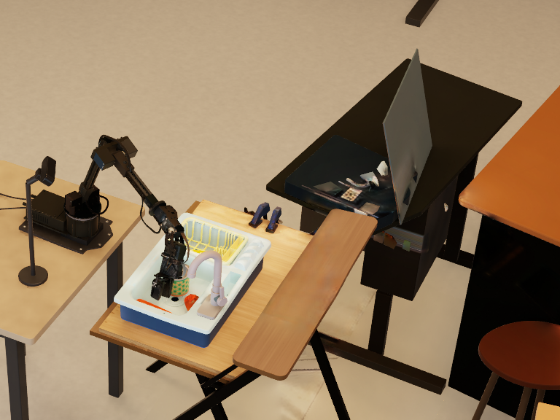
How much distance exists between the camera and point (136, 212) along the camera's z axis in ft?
12.378

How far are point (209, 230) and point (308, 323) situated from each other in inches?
17.07

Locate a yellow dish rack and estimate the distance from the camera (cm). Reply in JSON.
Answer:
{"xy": [227, 256], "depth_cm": 351.1}

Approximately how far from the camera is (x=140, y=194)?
3.358 m

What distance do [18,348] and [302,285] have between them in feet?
2.409

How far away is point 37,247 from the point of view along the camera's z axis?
362.8 centimetres

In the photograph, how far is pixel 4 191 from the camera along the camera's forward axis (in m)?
3.807

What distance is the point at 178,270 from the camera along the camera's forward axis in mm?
3313

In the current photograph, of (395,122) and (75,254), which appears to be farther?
(395,122)

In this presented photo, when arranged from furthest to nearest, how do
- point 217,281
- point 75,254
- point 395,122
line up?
point 395,122 > point 75,254 > point 217,281

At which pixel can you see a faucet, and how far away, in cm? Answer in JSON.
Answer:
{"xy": [204, 310], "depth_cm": 331.3}

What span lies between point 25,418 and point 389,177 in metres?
1.259

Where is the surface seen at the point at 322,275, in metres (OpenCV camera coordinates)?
(0.107, 0.166, 3.437)

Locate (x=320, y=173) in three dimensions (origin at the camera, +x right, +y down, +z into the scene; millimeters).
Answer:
(119, -106, 4020)

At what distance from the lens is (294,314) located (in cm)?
331.7

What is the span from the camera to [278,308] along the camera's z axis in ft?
10.930

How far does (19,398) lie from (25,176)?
0.671 m

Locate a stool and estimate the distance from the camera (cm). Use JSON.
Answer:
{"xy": [532, 345], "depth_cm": 386.7}

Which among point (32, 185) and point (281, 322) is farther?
point (32, 185)

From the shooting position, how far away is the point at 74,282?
11.574 ft
